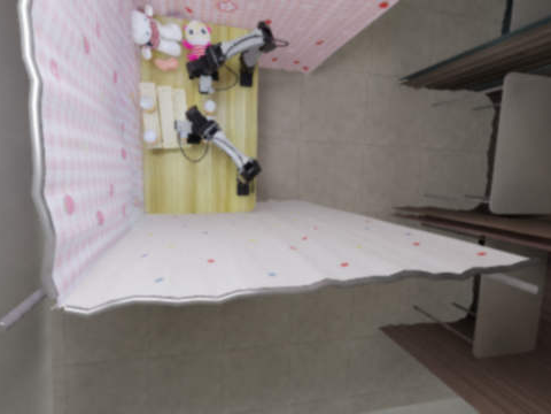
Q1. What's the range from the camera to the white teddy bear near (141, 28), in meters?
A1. 1.40 meters.

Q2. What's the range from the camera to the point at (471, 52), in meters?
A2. 2.08 meters.

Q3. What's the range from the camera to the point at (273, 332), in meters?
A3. 2.76 meters.

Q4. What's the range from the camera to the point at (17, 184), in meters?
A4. 1.81 meters.

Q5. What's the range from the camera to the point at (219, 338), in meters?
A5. 2.63 meters.

